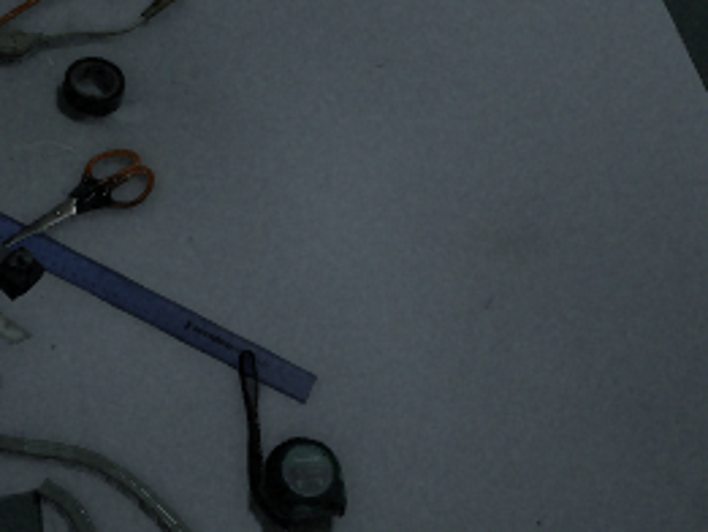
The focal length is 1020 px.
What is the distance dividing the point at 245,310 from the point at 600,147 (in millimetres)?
459

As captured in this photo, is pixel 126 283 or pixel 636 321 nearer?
pixel 126 283

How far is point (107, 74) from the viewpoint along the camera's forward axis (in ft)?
3.149

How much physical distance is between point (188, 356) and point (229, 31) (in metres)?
0.375

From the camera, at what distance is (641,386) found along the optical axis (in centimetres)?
99.1

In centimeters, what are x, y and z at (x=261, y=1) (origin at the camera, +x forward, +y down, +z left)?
(108.4, -28.5, 10.0)

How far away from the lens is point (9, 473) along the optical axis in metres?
0.767

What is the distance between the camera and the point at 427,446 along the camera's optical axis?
35.07 inches

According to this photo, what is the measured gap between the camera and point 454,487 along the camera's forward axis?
0.880m

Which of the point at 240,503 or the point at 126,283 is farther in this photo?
the point at 126,283

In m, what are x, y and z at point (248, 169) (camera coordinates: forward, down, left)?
(0.973, -0.093, 0.103)

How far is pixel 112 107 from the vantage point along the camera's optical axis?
0.947m

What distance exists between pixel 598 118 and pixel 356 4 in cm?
29.4

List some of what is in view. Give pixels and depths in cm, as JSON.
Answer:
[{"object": "white power cord", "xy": [9, 42], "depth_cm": 93.8}, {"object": "blue ruler", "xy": [96, 280], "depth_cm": 86.5}]

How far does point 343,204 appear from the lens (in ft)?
3.239

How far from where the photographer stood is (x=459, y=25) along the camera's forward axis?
45.49 inches

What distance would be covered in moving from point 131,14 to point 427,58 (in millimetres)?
322
